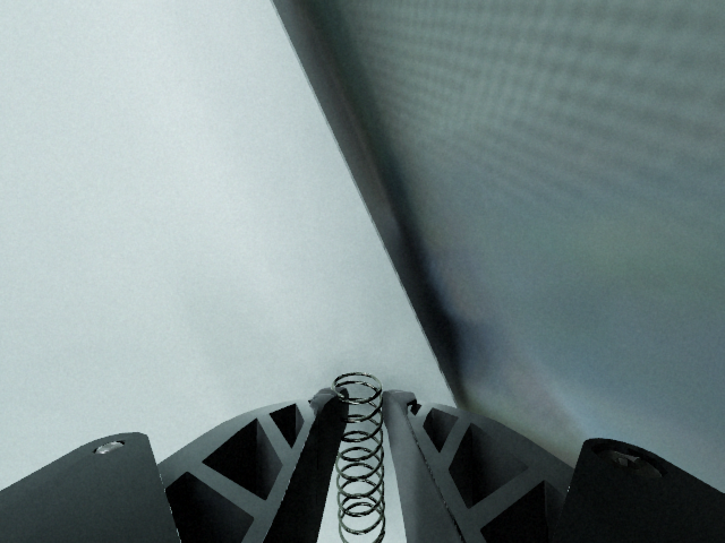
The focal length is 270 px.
**Can you estimate how far the metal spring @ (368, 385) is from the surface at (646, 386), in centimetres? Return JSON.**
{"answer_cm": 6.8}

**Depth comparison between the metal spring @ (368, 385) and the surface at (421, 367): which is farther? Return JSON.**
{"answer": "surface at (421, 367)"}

**How far is the surface at (312, 103) from me, looking through this camera, in centimetres? Return JSON.**
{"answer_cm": 10.0}

**How far is the surface at (497, 322) located from the surface at (421, 367), in centimetres? Return JSON.**
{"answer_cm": 3.7}

**Depth check: is the surface at (646, 201) in front of the surface at (135, 417) from the camera's point of view? Return JSON.**
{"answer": true}

**How far off is the surface at (646, 386) from whoever took this picture, in centimetres? Return JSON.**
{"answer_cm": 6.0}

